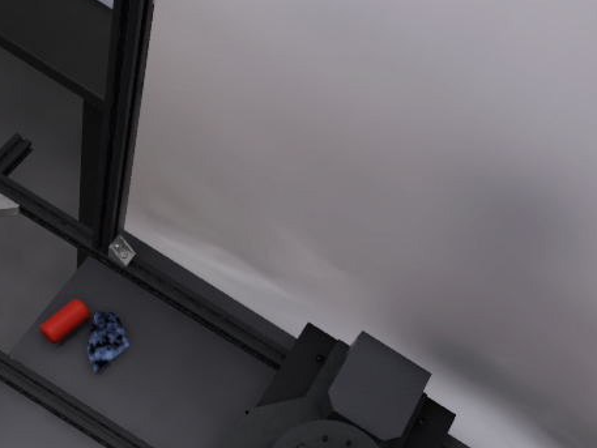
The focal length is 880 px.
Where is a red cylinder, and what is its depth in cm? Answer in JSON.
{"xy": [56, 327], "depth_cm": 87.2}
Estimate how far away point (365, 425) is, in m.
0.84
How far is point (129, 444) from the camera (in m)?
0.85
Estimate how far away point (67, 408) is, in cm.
84.8
